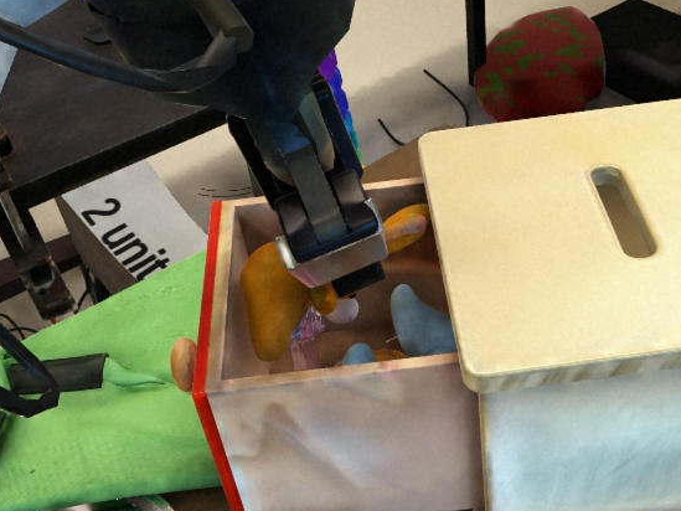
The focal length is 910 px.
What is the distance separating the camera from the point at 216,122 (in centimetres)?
62.4

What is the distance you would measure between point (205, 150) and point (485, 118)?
58.3cm

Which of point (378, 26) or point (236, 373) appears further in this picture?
point (378, 26)

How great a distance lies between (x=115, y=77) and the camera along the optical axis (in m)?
0.19

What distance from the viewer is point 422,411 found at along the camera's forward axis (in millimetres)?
330

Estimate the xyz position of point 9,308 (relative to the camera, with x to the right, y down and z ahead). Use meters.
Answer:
(-0.569, 0.091, 1.595)

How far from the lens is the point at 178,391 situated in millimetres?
448

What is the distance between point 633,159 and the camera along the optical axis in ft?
1.21

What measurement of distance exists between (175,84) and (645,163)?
0.768ft

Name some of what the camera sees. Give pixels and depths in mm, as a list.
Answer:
- orange plush toy (272,320): 358 mm

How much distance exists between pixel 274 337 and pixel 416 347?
7.2cm

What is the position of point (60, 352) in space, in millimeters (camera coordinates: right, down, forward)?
(-145, 50, 477)

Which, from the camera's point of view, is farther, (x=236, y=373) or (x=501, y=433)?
(x=236, y=373)

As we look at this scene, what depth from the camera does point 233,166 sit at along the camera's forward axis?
1.83 m

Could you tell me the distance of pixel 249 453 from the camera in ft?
1.12

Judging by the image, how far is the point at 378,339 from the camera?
1.459 feet

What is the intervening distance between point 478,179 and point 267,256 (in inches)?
3.65

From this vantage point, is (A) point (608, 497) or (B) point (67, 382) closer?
(A) point (608, 497)
